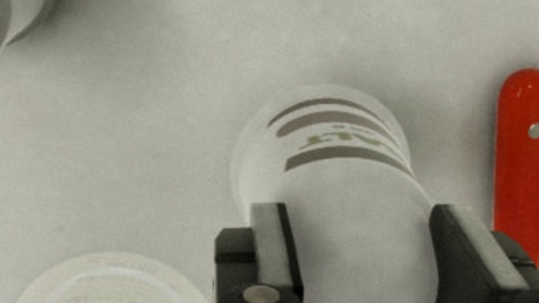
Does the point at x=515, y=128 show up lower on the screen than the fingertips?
No.
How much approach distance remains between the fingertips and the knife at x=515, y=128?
Depth-wise, along the approach, the knife at x=515, y=128 lies in front of the fingers by 85 mm.
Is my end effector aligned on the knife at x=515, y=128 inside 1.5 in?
No
